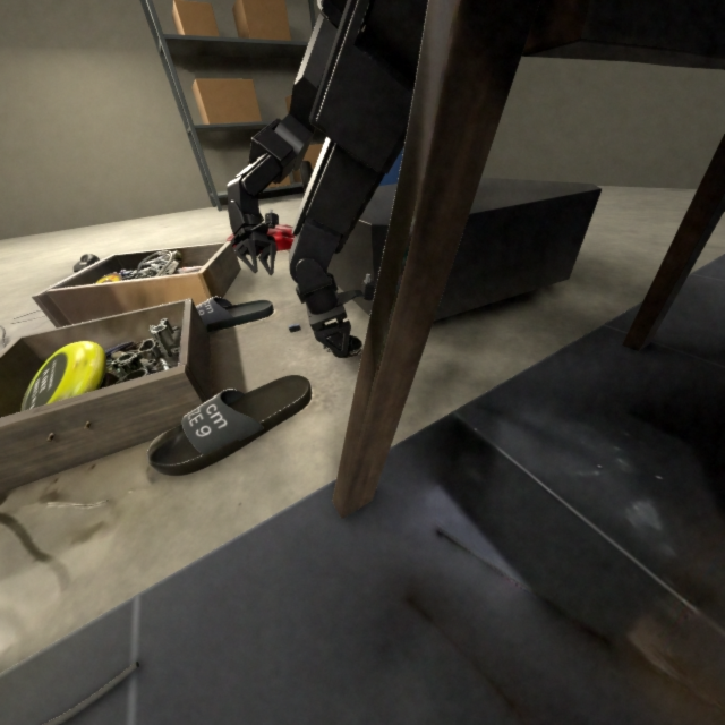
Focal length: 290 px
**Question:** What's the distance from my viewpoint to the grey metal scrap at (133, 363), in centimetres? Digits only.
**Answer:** 54.2

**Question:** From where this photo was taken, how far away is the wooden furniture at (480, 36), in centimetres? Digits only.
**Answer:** 13.7

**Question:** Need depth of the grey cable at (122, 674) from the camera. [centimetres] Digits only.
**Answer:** 24.7

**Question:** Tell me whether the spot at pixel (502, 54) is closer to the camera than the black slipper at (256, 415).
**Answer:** yes

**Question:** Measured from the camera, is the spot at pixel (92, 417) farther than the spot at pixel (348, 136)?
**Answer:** yes

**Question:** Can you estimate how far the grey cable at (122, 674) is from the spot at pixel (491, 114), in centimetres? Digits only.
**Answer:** 50.3

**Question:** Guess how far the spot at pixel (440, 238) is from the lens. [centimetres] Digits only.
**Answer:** 19.0

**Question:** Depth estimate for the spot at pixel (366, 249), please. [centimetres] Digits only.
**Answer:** 58.5

